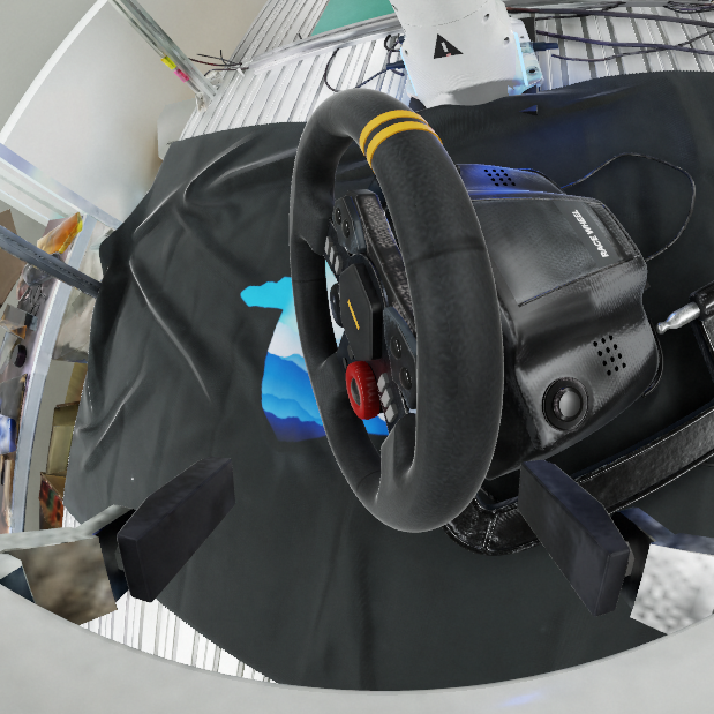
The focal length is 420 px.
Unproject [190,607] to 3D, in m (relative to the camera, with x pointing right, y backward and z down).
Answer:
(-0.224, -0.476, 0.352)

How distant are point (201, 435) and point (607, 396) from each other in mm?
464

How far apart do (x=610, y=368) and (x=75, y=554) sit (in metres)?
0.286

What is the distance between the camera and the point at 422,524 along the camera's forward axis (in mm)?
192

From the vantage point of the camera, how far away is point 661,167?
1.063 feet

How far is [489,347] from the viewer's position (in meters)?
0.138

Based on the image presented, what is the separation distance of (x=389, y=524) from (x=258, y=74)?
0.838 m

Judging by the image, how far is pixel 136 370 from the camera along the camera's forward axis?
2.012 ft

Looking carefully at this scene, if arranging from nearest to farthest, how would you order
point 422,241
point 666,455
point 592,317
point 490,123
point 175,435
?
1. point 422,241
2. point 592,317
3. point 666,455
4. point 490,123
5. point 175,435

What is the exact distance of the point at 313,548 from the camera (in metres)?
0.420

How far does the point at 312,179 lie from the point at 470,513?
29.0 centimetres

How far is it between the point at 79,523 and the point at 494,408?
2.639 feet

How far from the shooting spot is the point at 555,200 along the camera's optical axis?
0.269 metres

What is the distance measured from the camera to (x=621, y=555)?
0.061 m

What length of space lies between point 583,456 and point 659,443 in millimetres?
70

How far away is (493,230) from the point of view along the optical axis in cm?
24.3

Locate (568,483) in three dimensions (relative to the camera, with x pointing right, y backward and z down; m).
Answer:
(0.053, -0.095, 0.035)

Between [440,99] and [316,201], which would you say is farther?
[440,99]

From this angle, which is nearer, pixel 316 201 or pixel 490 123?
pixel 316 201

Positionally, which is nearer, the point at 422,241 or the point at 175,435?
the point at 422,241

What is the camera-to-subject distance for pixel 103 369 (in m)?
0.667

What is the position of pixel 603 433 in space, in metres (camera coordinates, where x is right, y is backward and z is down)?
(0.210, -0.317, 0.076)

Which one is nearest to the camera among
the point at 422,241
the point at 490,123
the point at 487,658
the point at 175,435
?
the point at 422,241
